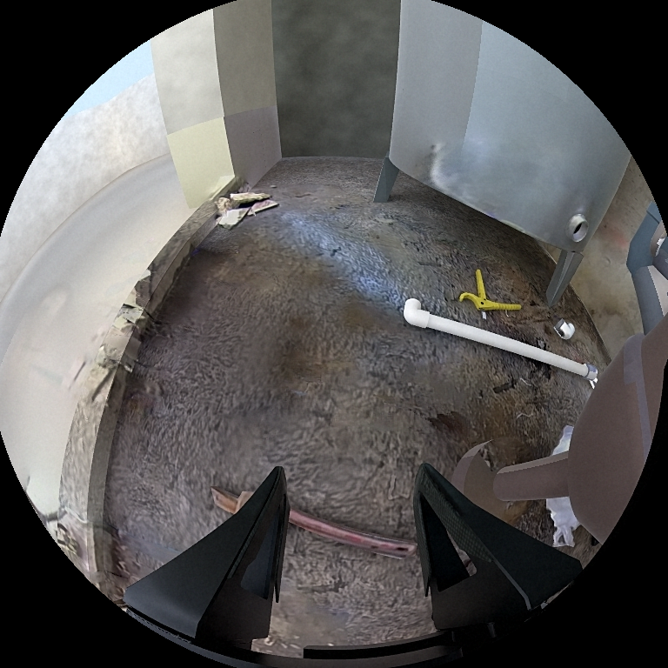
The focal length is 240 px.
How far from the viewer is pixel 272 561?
0.06 m

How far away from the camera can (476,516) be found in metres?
0.05

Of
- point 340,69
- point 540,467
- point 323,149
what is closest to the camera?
point 540,467

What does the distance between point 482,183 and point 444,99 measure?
0.747ft

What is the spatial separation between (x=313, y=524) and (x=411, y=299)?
474mm

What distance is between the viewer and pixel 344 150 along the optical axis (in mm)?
1264

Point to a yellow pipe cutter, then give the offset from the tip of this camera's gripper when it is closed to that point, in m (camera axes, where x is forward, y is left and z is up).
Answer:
(479,303), offset (0.445, -0.368, 0.143)

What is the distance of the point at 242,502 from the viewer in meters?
0.29

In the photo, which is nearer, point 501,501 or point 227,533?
point 227,533

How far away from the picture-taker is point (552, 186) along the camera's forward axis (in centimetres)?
29.9

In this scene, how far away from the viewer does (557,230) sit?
0.37 metres

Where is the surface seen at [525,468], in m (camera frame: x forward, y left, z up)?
(0.219, -0.266, -0.186)

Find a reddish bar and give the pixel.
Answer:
[346,532]

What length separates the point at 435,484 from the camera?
7.3cm

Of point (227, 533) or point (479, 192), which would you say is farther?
point (479, 192)

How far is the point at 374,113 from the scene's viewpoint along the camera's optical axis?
1.02 m

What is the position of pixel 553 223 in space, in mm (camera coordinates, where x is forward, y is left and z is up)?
(366, -538, 270)

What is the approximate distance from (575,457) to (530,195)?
53.9 cm

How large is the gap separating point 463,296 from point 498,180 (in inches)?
12.16

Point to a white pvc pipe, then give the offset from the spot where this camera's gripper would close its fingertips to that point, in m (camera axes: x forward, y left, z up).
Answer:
(548, 357), offset (0.328, -0.517, 0.005)
